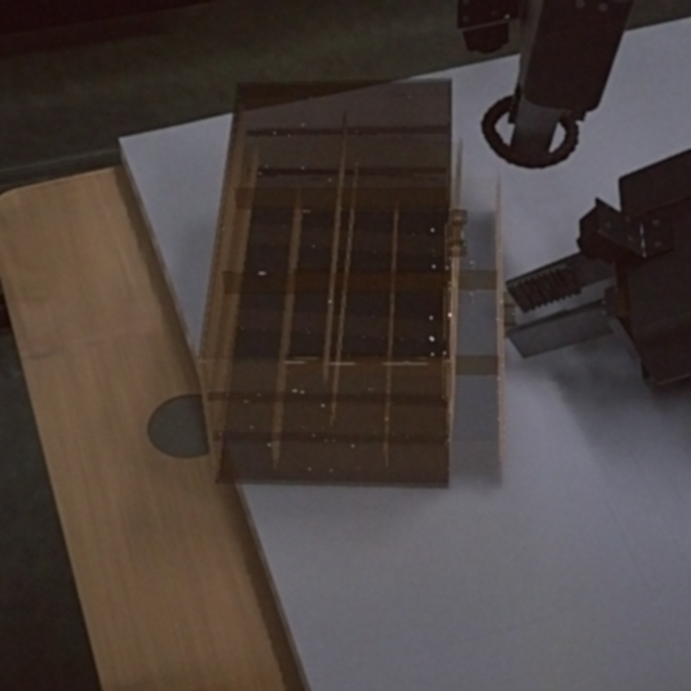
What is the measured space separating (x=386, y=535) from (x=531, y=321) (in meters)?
0.158

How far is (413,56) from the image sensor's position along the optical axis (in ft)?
7.272

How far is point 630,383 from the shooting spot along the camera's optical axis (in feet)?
3.350

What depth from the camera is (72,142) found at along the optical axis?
6.955 ft

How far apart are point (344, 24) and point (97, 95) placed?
337 mm

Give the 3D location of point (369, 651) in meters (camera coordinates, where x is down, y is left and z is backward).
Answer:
(0.158, -0.012, -0.900)

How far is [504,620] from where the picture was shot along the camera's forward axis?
35.83 inches

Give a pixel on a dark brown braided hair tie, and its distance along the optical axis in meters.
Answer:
(568, 128), 1.019 meters

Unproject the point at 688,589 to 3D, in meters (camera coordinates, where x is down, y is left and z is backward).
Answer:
(0.129, -0.181, -0.920)

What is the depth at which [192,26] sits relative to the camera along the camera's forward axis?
7.465 ft

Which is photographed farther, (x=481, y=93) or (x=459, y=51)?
(x=459, y=51)

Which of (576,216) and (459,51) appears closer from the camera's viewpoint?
(576,216)

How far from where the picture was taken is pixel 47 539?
5.589ft

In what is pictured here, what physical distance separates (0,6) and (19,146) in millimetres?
170

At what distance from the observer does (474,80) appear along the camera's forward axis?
4.011 ft

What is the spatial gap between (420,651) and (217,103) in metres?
1.360

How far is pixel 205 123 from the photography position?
1199mm

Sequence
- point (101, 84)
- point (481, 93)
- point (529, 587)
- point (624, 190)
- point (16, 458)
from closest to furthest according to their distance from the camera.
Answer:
point (529, 587) < point (624, 190) < point (481, 93) < point (16, 458) < point (101, 84)
